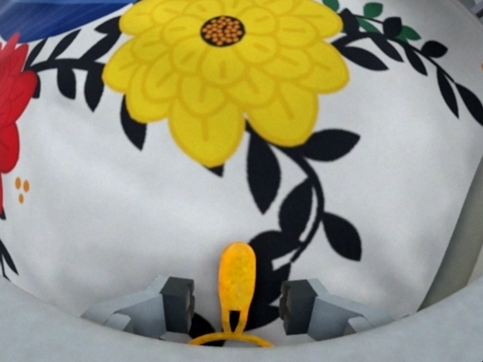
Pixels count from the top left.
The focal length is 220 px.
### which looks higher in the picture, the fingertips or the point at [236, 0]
The point at [236, 0]

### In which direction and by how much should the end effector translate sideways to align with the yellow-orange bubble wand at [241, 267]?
Right 0.002 m

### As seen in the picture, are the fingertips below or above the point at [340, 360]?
Above

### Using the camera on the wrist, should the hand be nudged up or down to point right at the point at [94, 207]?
Up

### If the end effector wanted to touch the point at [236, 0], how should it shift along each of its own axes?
Left 0.000 m / up 0.150 m / forward 0.014 m

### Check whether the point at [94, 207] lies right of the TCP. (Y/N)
N

